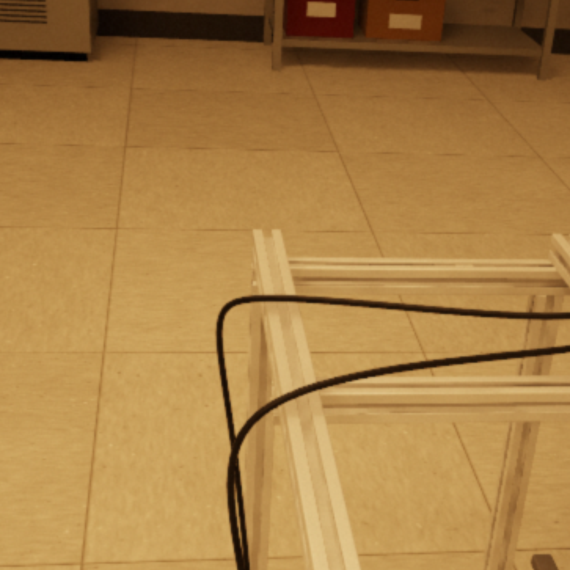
distance camera pixel 465,525
Report lengths in m.
Answer:
1.61
Say the depth of pixel 193,536. Report lengths in m.
Answer:
1.56
For this photo, is pixel 440,270 or pixel 429,300 closer to the camera?
Answer:
pixel 440,270
which of pixel 0,388 and pixel 57,533 does the camera see from farther away
Answer:
pixel 0,388
